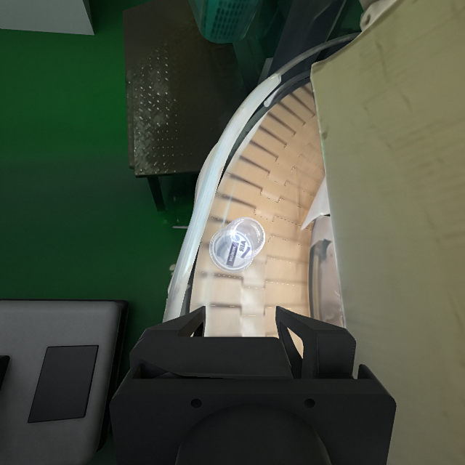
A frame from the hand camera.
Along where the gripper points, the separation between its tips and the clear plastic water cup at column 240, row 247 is 2.0 inches.
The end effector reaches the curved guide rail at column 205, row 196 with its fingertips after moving 1.6 inches to the left, 3.9 inches up and 3.6 inches forward.
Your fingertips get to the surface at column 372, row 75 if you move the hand 4.2 inches to the right, 7.7 inches up and 0.9 inches forward.
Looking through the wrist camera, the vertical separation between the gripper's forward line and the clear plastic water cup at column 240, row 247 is 1.8 inches up.
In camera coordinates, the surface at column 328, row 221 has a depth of 12.1 inches.
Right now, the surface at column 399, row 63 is 9.1 inches from the gripper tips.
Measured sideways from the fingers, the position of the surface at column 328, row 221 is 5.5 inches to the right.
